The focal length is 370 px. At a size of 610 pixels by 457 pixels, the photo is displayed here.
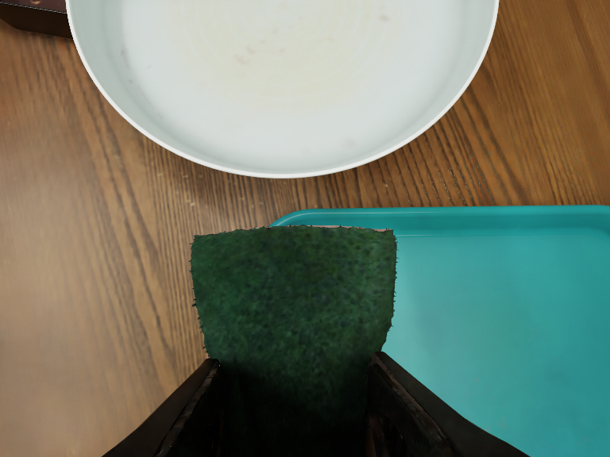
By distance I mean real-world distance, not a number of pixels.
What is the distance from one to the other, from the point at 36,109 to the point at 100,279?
0.141 metres

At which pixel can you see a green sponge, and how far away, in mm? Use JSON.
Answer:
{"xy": [268, 317], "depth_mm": 90}

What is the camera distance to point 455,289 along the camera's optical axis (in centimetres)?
27.1

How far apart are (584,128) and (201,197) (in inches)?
12.04

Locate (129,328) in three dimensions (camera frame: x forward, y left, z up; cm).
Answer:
(26.3, 12.3, -7.1)

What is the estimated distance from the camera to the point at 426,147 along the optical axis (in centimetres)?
29.1

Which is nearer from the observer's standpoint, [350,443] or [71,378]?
[350,443]

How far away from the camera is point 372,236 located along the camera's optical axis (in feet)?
0.316

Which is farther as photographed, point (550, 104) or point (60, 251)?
point (550, 104)

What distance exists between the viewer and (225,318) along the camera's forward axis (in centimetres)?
9.1

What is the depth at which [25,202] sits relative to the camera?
27.4cm

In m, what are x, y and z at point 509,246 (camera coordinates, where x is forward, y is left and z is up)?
(0.278, -0.152, -0.013)

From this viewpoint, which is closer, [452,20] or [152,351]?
[452,20]

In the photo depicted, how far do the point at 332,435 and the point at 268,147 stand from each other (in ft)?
0.388

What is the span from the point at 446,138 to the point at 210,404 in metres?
0.274

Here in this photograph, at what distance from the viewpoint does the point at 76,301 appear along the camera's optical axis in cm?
26.5

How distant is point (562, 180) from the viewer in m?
0.291

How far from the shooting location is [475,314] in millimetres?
269
